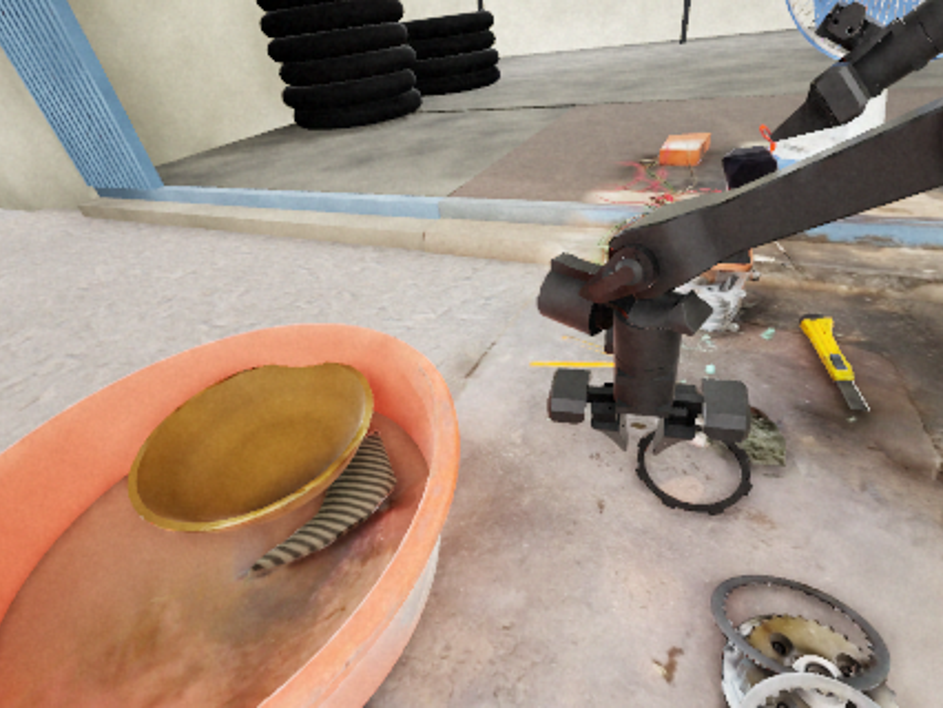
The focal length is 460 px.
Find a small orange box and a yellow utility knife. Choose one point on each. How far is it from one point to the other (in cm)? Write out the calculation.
Small orange box: at (693, 142), depth ≈ 111.4 cm
Yellow utility knife: at (822, 346), depth ≈ 63.9 cm
Difference in the image plane ≈ 50.1 cm
Depth difference = 111.4 - 63.9 = 47.5 cm
Distance = sqrt(difference in the image plane^2 + depth difference^2) = sqrt(50.1^2 + 47.5^2) = 69.0 cm
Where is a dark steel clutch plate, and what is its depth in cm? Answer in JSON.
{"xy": [882, 660], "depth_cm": 32.4}
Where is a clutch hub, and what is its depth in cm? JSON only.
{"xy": [826, 658], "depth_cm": 33.2}
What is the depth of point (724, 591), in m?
0.40
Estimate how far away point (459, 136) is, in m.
1.69
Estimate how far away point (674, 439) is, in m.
0.45
